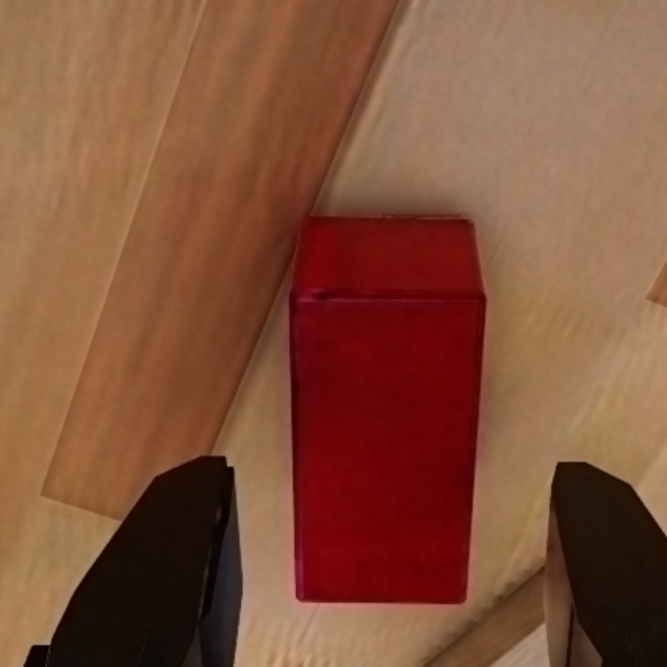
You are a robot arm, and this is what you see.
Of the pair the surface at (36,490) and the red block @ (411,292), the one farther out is the surface at (36,490).
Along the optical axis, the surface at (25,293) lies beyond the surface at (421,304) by 3.7 centimeters.
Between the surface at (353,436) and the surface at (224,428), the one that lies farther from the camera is the surface at (224,428).
